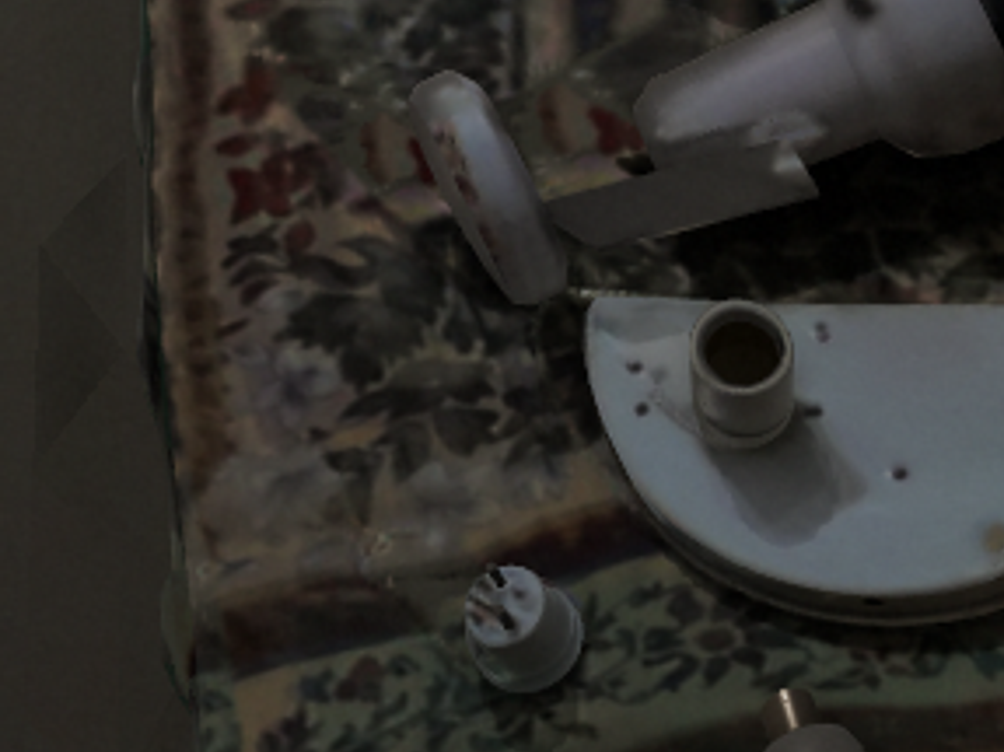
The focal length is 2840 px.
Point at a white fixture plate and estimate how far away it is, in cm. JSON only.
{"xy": [844, 477], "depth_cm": 110.9}
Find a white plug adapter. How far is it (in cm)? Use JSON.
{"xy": [547, 631], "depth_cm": 108.5}
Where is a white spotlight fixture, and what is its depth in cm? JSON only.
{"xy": [862, 57], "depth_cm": 114.1}
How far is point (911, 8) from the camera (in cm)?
113.2
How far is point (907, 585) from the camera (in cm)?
108.2
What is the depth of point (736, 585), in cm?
110.9
